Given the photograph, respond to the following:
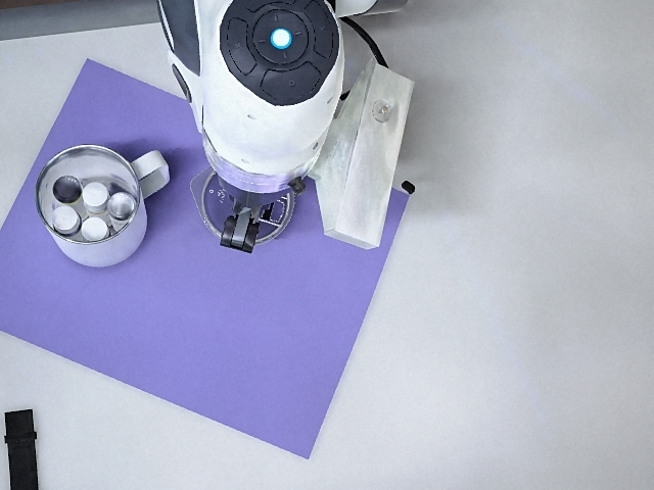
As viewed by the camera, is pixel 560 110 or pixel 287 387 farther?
pixel 560 110

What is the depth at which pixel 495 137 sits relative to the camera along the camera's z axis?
3.386 ft

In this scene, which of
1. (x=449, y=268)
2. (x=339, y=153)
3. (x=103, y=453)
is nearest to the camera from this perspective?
(x=339, y=153)

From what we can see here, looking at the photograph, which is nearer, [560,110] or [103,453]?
[103,453]

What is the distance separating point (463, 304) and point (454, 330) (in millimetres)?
26

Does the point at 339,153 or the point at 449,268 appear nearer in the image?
the point at 339,153

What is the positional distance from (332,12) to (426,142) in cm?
41.4

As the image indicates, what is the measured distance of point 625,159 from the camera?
1.041m

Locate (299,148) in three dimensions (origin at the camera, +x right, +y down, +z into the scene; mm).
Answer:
(-17, -62, 686)

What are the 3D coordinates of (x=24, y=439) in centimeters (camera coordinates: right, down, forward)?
(-26.0, 16.7, 92.2)

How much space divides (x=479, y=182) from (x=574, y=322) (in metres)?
0.158

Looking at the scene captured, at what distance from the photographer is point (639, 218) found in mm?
1030

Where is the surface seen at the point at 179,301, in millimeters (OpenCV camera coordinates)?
(-132, 51, 964)

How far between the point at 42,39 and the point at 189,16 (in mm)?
395

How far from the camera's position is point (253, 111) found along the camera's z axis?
2.052 ft

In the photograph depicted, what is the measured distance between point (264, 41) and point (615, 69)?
55.5 cm

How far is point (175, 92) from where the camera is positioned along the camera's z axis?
3.305ft

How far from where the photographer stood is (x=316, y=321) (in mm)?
974

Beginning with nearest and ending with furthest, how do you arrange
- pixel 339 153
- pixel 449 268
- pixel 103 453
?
pixel 339 153
pixel 103 453
pixel 449 268

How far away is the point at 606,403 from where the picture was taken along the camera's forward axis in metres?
0.989

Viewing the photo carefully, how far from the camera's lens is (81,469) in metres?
0.927

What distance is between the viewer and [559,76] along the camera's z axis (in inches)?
41.44

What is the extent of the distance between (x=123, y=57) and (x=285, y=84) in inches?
17.27
